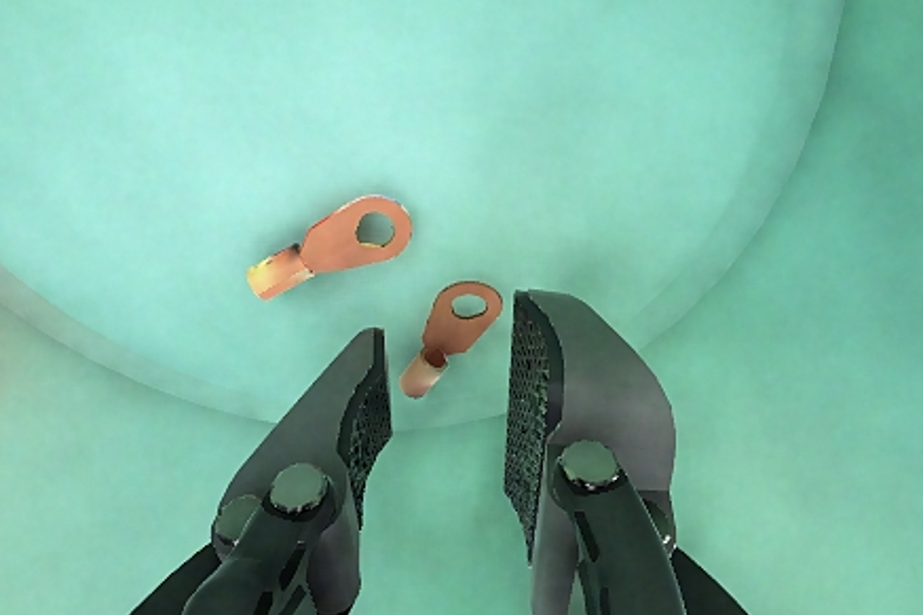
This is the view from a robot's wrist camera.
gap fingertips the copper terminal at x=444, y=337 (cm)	1.3
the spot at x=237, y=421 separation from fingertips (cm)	7.7
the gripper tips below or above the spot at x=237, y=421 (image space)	above
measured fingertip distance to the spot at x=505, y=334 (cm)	2.0
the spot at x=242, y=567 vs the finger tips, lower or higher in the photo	lower
